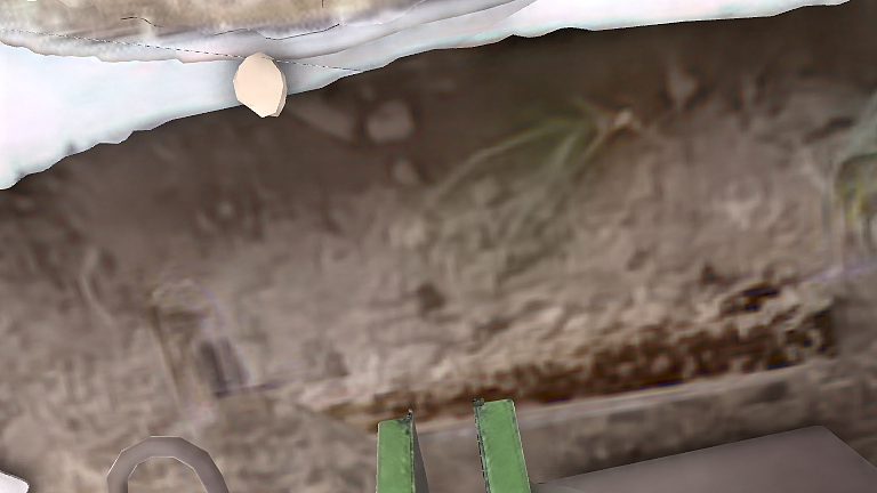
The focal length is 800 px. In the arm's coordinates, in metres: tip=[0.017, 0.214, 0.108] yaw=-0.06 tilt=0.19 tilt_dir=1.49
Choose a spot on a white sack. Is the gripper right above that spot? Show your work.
White sack: pixel (334, 45)
Going straight down, the gripper lands at: (436, 287)
Error right in the picture ≈ -0.020 m
Error up in the picture ≈ 0.092 m
Picture right, in the arm's axes = (cos(yaw), sin(yaw)) = (cos(-0.06), sin(-0.06)) = (0.998, -0.060)
Picture up, in the arm's axes = (-sin(yaw), cos(yaw)) = (0.060, 0.998)
Move = error right × picture right + error up × picture up = -0.020 × (0.998, -0.060) + 0.092 × (0.060, 0.998) = (-0.014, 0.093) m
Target = tip + move = (0.017, 0.214) + (-0.014, 0.093) = (0.003, 0.307) m
Length of the move = √((-0.014)² + 0.093²) = 0.094 m
Lined up (within 0.02 m)? 0.094 ≥ 0.02, so no
